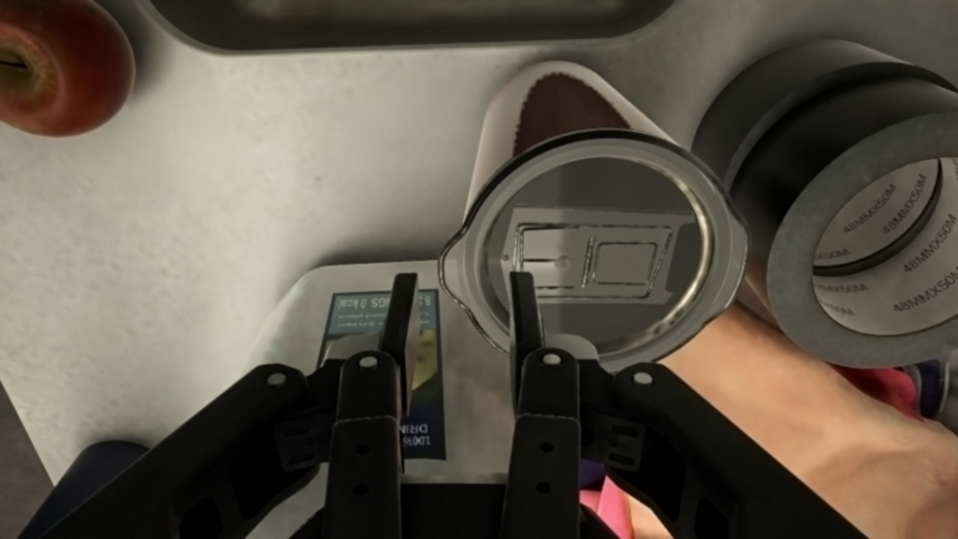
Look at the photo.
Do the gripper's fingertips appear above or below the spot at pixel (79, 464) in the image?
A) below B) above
B
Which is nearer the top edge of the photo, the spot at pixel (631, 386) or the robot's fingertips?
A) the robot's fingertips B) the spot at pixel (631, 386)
A
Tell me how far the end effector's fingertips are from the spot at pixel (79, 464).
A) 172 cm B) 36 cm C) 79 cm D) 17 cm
B
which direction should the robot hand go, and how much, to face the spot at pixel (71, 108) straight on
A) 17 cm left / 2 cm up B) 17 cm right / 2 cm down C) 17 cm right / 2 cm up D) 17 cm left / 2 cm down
A
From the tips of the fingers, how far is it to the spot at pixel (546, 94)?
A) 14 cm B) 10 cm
B
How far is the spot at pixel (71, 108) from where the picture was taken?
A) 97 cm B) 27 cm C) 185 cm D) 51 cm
B
